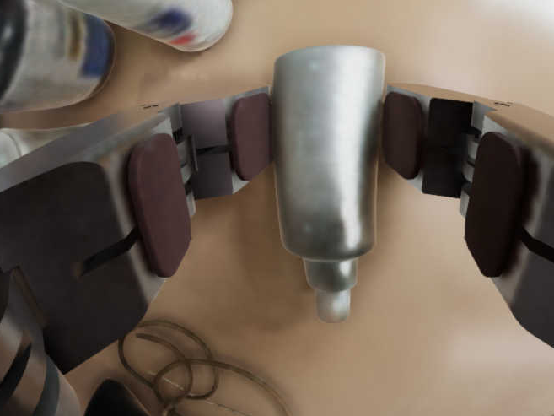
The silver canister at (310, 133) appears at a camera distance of 12.2 centimetres.
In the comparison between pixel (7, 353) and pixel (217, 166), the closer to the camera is pixel (7, 353).
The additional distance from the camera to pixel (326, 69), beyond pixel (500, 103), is 3.1 centimetres.
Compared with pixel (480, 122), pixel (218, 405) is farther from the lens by 13.5 centimetres.
